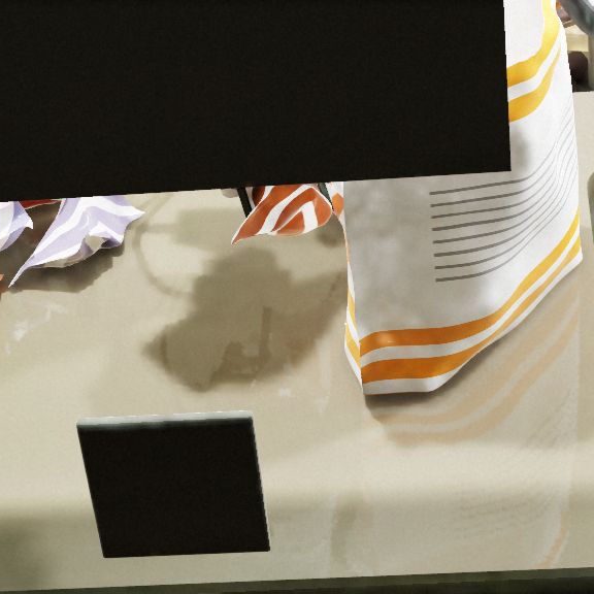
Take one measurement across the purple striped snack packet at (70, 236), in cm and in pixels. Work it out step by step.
Real size ≈ 4.4 cm
Opposite edges: (59, 209), (80, 260)
Apparent size = sqrt((80 - 59)^2 + (260 - 209)^2) = 55 px
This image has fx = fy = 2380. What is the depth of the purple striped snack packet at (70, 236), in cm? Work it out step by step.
Distance from the camera = focal length * real size / apparent size = 2380 * 4.4 / 55 = 190.4 cm
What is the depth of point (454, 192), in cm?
162.9
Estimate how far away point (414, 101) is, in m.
1.202
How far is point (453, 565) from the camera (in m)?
1.602
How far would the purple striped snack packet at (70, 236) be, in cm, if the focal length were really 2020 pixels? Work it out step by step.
Distance from the camera = focal length * real size / apparent size = 2020 * 4.4 / 55 = 161.6 cm
